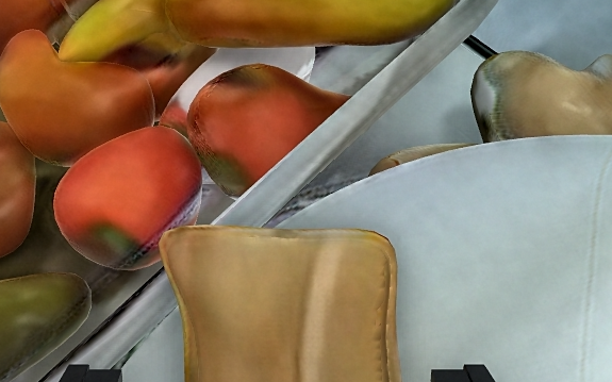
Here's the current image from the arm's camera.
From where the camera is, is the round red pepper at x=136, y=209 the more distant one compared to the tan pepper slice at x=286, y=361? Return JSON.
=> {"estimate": true}
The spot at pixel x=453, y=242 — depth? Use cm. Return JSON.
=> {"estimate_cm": 21.3}
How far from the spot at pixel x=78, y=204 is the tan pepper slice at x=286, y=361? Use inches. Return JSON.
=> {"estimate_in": 5.2}
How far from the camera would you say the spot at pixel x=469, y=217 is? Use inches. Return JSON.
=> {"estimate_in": 8.6}
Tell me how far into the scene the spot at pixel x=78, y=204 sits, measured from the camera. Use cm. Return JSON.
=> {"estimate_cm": 27.3}
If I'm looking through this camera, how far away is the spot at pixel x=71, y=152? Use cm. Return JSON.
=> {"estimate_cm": 31.7}
